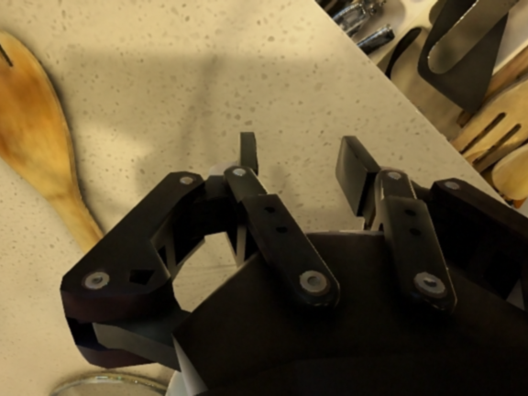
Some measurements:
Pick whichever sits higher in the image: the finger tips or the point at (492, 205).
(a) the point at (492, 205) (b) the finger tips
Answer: (b) the finger tips
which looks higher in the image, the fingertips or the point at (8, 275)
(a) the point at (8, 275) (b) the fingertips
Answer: (b) the fingertips
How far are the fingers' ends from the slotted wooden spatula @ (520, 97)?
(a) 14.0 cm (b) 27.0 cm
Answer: (b) 27.0 cm
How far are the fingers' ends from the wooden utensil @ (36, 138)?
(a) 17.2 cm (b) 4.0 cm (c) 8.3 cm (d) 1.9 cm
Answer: (a) 17.2 cm
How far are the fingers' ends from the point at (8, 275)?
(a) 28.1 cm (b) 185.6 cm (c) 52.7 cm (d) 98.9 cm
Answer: (a) 28.1 cm
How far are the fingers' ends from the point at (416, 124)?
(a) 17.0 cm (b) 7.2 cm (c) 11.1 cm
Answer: (c) 11.1 cm
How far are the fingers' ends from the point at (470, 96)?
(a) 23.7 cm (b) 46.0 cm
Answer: (a) 23.7 cm
